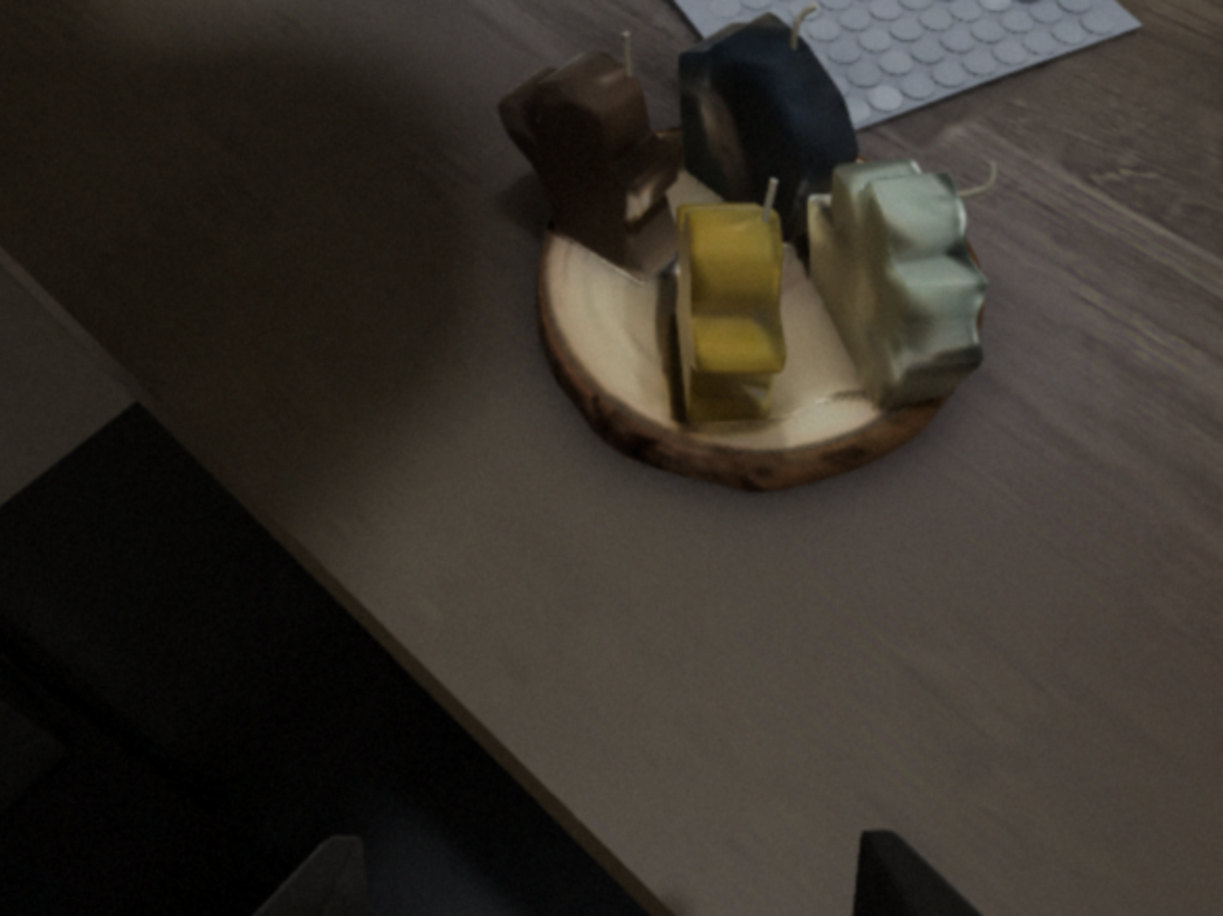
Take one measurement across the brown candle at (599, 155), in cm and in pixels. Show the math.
Actual size ≈ 5.5 cm
Edges: (561, 68), (651, 275)
Size in the image = √((651 - 561)² + (275 - 68)²) = 226 px
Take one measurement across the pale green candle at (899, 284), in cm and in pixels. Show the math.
Actual size ≈ 5.4 cm
Edges: (897, 404), (903, 158)
Size in the image = √((903 - 897)² + (404 - 158)²) = 246 px
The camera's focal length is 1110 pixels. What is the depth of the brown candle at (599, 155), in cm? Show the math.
Depth = focal length · actual size / size in the image = 1110 · 5.5 / 226 = 27.0 cm
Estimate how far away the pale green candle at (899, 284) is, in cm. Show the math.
Depth = focal length · actual size / size in the image = 1110 · 5.4 / 246 = 24.4 cm
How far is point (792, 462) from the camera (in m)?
0.246
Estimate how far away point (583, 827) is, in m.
0.217
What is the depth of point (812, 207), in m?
0.263
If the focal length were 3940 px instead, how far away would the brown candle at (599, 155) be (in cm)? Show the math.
Depth = focal length · actual size / size in the image = 3940 · 5.5 / 226 = 95.9 cm
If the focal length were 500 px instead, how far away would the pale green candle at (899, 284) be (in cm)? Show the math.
Depth = focal length · actual size / size in the image = 500 · 5.4 / 246 = 11.0 cm
